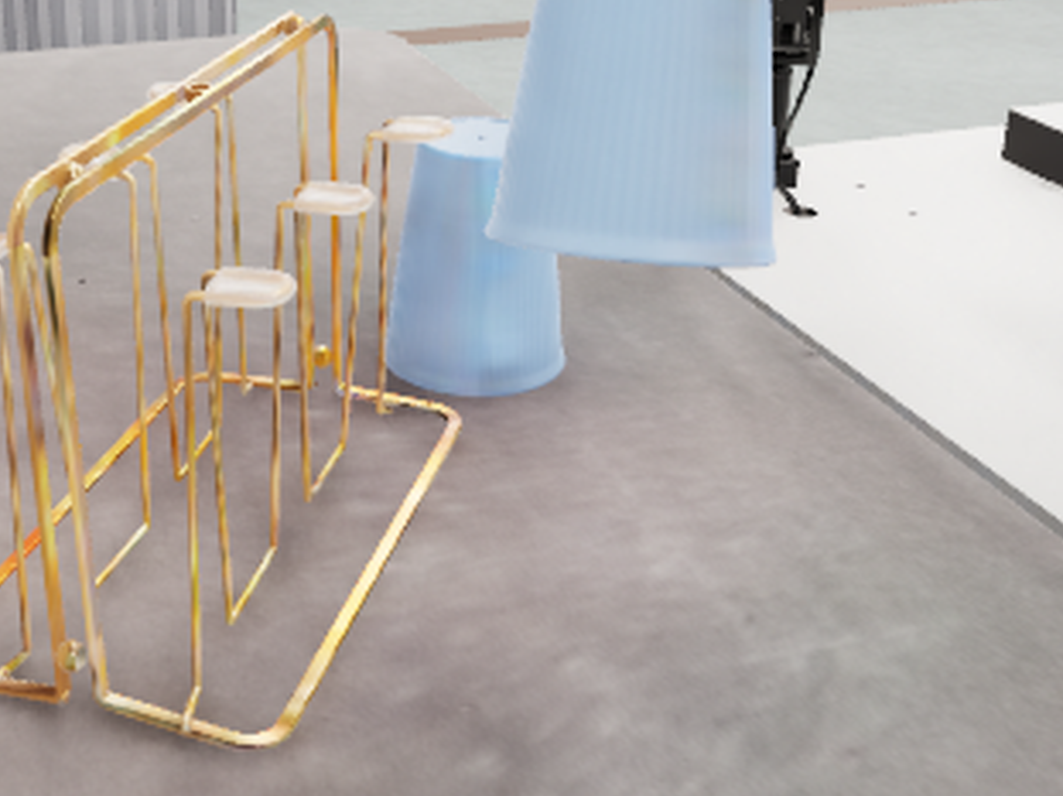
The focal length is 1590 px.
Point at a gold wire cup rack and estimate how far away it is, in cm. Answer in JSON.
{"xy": [251, 285], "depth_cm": 45.9}
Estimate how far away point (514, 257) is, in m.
0.683
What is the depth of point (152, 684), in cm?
51.5
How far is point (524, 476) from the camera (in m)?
0.635
